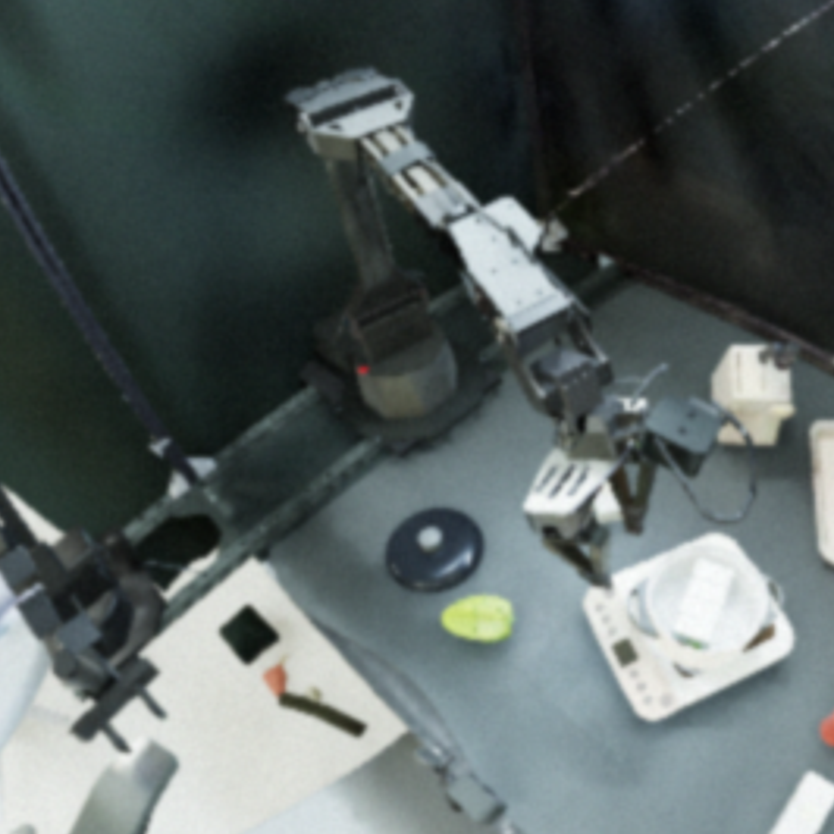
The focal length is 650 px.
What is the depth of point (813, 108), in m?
0.587
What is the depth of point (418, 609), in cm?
71.0
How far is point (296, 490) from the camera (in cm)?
85.0
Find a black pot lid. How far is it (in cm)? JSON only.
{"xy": [431, 562], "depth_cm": 72.7}
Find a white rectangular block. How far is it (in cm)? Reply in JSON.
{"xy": [813, 813], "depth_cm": 48.2}
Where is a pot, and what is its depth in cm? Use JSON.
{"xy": [744, 619], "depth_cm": 59.1}
